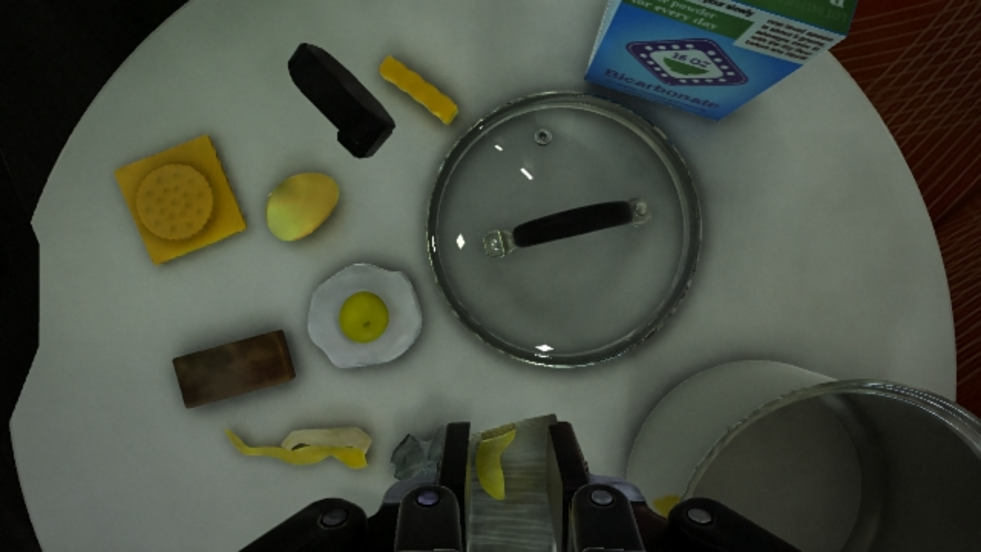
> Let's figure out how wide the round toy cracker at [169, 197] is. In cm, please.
5 cm
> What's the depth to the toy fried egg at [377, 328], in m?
0.32 m
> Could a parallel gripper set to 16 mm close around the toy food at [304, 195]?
no
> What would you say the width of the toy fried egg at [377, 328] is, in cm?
7 cm
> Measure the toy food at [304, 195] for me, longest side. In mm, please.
50 mm
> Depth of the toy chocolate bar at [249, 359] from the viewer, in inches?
13 in
